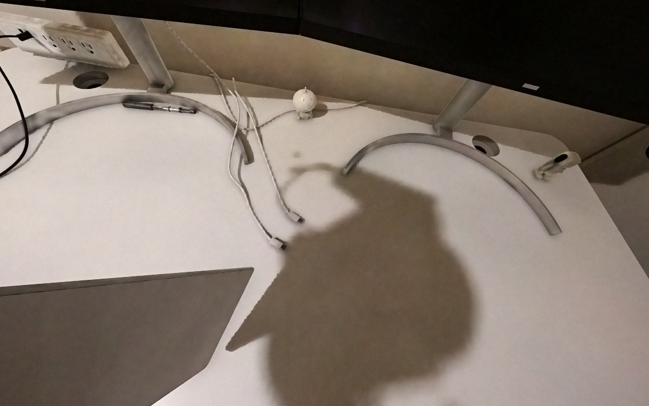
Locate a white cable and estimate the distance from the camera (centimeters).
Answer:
(294,216), 35.8 centimeters

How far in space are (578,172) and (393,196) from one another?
46.4 cm

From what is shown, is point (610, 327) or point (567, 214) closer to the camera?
point (610, 327)

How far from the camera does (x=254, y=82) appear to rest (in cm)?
53.0

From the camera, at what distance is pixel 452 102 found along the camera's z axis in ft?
1.46

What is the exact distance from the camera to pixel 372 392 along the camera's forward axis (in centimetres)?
27.8

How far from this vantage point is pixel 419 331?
1.035ft

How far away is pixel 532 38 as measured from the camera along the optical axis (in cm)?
23.5

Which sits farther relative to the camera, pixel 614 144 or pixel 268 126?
pixel 614 144

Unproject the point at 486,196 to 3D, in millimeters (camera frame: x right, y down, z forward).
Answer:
(320, -14, 442)

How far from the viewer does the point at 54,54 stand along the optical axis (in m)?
0.44

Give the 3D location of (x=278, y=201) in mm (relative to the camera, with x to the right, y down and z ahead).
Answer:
(-83, -4, 375)

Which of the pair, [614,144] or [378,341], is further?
[614,144]

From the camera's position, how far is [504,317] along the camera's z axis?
1.117 feet

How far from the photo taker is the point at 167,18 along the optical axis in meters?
0.25

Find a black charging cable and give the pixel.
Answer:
(23, 153)

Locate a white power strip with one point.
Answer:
(78, 42)

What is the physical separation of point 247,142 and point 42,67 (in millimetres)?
494

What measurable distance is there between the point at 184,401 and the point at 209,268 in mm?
143

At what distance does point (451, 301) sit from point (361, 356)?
0.526ft

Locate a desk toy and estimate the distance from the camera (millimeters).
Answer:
(571,159), 425 millimeters
